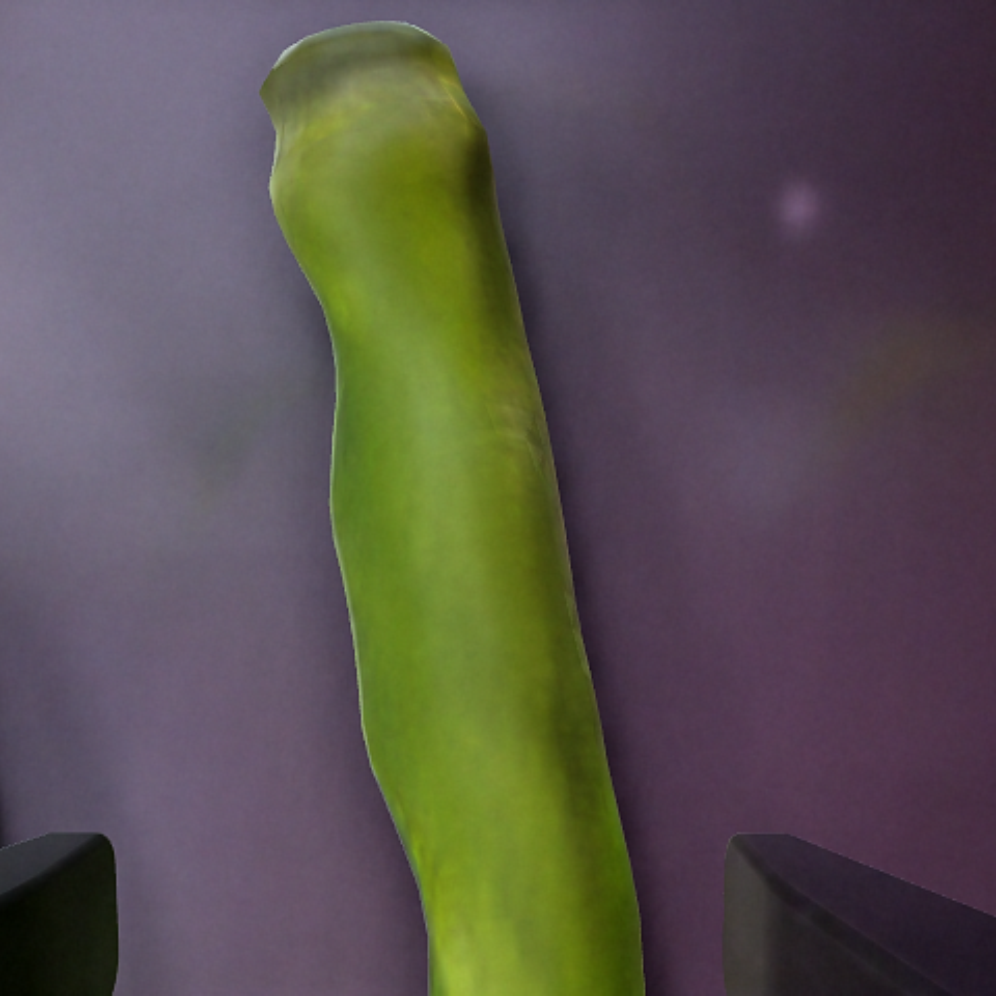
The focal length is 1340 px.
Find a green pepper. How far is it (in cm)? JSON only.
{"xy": [430, 656], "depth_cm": 14.5}
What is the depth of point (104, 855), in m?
0.09
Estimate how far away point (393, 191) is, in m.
0.16
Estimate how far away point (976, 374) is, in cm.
18.2
